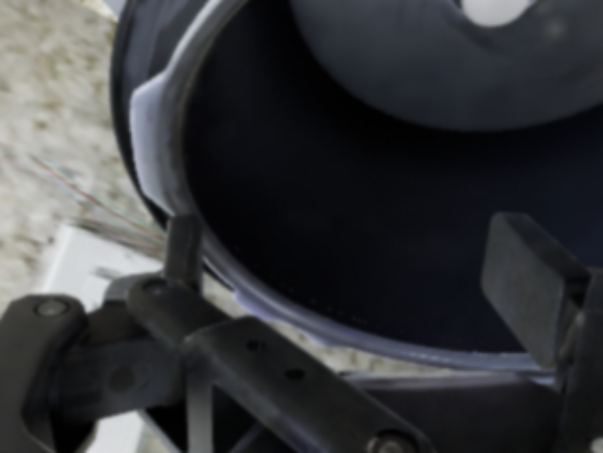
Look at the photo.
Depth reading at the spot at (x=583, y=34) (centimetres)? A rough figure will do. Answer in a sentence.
The camera is separated from the spot at (x=583, y=34) by 29 cm.

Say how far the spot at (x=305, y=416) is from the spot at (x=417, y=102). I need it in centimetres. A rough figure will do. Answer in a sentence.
The spot at (x=305, y=416) and the spot at (x=417, y=102) are 26 cm apart.

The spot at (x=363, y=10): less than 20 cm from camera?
Nope

